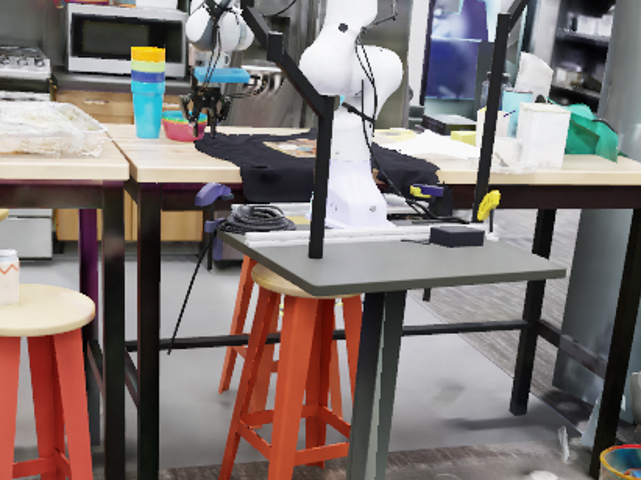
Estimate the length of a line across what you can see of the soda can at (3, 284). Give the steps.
True size ≈ 12.6 cm
Edge pixels: (3, 249), (3, 305)
Size in the image = 305 - 249 = 56 px
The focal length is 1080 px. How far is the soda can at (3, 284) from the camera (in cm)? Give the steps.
Depth = focal length × true size / size in the image = 1080 × 12.6 / 56 = 243.0 cm
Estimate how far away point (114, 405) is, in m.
2.82
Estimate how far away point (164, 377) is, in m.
4.00
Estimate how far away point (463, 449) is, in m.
3.68
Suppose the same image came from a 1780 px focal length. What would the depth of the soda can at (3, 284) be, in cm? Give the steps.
Depth = focal length × true size / size in the image = 1780 × 12.6 / 56 = 400.5 cm
